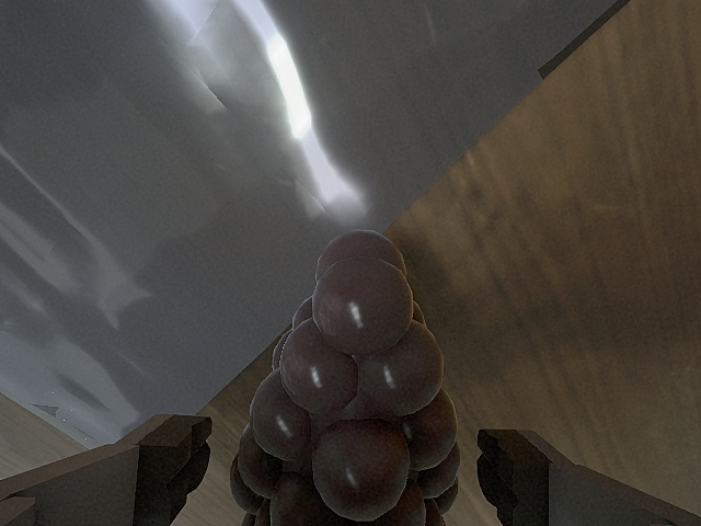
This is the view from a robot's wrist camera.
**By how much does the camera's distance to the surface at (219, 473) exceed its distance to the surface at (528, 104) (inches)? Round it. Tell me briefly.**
Around 3 in, I think.

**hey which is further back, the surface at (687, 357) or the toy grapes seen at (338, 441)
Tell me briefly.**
The surface at (687, 357) is further.

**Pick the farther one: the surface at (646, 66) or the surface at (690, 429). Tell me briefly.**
Probably the surface at (690, 429).

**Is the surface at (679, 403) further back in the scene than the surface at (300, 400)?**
yes

